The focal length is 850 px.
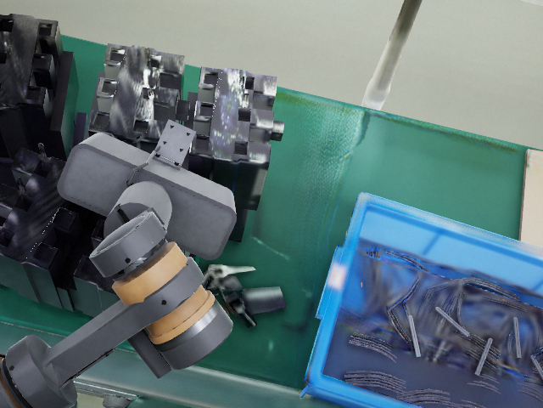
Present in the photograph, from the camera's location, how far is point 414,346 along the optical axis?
3.409 ft

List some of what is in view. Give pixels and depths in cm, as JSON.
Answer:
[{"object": "blue plastic bin", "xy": [492, 256], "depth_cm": 105.0}]

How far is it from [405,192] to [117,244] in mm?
685

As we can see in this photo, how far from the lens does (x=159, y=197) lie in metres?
0.63

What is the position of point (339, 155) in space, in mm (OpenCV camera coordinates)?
(94, -66, 1164)

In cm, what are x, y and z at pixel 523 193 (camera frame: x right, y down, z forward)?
(34.9, -1.5, 117.2)

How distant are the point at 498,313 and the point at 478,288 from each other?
40mm

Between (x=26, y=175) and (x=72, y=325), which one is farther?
(x=72, y=325)

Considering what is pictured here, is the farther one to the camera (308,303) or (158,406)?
(308,303)

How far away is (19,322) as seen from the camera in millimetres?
1019

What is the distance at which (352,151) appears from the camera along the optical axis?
116.9cm

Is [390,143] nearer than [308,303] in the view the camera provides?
No

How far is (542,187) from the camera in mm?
1173

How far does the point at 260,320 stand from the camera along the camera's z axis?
3.466 ft

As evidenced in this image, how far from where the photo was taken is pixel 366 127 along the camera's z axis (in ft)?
3.89

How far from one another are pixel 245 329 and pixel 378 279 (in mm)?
183

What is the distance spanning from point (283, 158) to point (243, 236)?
5.05 inches

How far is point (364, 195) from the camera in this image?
3.373 feet
